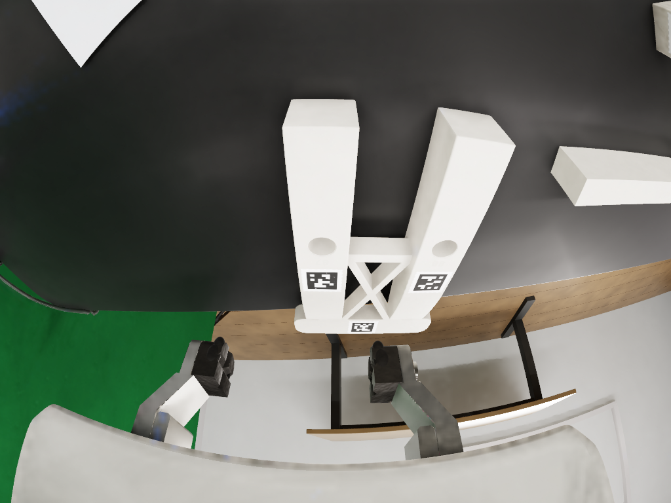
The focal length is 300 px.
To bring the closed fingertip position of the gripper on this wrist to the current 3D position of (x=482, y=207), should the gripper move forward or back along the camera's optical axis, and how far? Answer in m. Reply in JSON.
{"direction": "forward", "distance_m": 0.026}

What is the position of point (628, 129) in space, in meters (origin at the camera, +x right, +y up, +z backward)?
(0.190, 0.079, -0.117)

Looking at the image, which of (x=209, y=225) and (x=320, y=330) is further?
(x=320, y=330)

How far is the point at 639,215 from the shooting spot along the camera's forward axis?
0.17 meters

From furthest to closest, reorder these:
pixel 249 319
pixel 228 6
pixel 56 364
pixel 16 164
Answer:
pixel 249 319 > pixel 56 364 > pixel 16 164 > pixel 228 6

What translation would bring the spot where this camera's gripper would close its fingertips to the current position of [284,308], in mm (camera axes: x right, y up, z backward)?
(-34, -14, -167)

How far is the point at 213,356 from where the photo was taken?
0.329 ft

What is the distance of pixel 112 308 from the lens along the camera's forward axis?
304 mm

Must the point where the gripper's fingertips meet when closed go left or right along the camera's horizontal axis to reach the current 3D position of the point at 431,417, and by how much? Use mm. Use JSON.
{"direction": "right", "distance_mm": 45}

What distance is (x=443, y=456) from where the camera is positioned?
67mm

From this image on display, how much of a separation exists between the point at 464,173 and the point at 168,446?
6.00 inches

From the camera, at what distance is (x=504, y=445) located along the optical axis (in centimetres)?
6.6

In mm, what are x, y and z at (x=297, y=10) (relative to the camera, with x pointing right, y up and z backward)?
(-15, 98, -95)

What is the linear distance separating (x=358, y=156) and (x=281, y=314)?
1.80 m

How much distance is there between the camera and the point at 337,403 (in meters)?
1.85

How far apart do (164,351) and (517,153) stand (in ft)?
4.11

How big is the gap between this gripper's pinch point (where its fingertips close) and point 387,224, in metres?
0.11

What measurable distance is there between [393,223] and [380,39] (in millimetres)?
115

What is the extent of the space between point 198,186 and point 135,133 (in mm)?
52

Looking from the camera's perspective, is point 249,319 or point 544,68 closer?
point 544,68

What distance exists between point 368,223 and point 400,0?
132 mm

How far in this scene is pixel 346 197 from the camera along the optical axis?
0.14m

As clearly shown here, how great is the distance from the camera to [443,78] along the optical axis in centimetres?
11.7

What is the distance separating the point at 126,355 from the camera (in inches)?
32.85

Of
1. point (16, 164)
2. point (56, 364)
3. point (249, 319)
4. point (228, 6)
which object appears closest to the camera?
point (228, 6)

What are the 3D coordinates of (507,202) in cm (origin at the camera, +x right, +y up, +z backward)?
(11.4, 3.2, -17.5)

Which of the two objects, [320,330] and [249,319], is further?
[249,319]
